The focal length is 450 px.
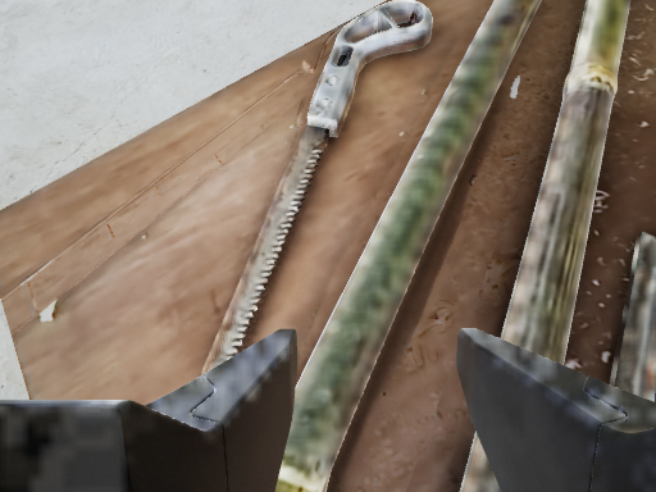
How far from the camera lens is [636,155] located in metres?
0.276

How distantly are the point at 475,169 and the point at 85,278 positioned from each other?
10.12 inches

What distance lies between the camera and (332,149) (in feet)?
1.024

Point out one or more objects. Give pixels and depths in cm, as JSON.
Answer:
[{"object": "pruning saw", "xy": [329, 113], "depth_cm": 30.5}, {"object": "green bamboo pole", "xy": [533, 320], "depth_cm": 20.8}]

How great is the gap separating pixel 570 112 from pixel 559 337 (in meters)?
0.146

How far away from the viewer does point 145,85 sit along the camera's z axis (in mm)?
1679

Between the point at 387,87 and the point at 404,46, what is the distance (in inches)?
1.59

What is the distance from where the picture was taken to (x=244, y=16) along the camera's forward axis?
1821 mm

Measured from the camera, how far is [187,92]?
1619mm

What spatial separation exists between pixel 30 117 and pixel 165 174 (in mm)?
1737

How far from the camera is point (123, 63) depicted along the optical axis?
177.1 centimetres

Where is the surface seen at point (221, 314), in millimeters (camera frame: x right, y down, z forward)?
(-62, 39, 259)

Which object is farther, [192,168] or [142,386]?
[192,168]

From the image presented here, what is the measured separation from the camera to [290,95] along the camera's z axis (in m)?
0.346

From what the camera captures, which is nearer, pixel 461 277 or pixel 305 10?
pixel 461 277

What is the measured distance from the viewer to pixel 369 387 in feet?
0.745

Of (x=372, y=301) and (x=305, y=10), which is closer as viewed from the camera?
(x=372, y=301)

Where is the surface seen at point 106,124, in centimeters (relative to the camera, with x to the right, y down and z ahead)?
(-78.1, -42.8, 159.2)
